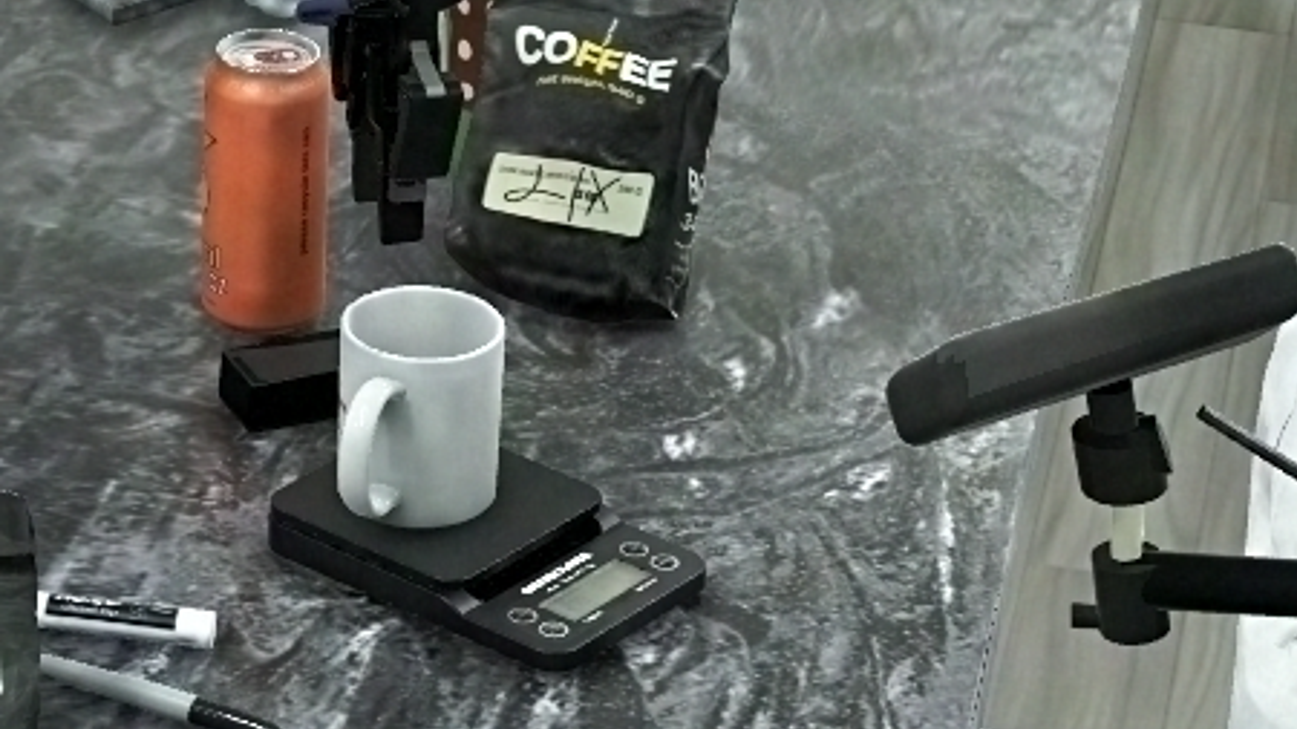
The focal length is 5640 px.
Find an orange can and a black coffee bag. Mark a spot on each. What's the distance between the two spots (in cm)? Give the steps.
Orange can: pixel (269, 208), depth ≈ 299.5 cm
Black coffee bag: pixel (575, 182), depth ≈ 305.6 cm
Difference across the image ≈ 16.0 cm
Depth difference = 305.6 - 299.5 = 6.1 cm
Straight-line distance = √(difference across the image² + depth difference²) = √(16.0² + 6.1²) = 17.1 cm
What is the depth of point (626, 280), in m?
3.054
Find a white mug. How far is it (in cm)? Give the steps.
Position in the image: (393, 430)
Opposite edges: (417, 527), (423, 285)
Size in the image = √((423 - 417)² + (527 - 285)²) = 242 px
Real size ≈ 12.4 cm
Distance = focal length × real size / size in the image = 5640 × 12.4 / 242 = 289.0 cm
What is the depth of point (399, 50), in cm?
271.8
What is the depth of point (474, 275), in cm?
308.9
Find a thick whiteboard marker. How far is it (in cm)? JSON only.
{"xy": [154, 626], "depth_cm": 274.8}
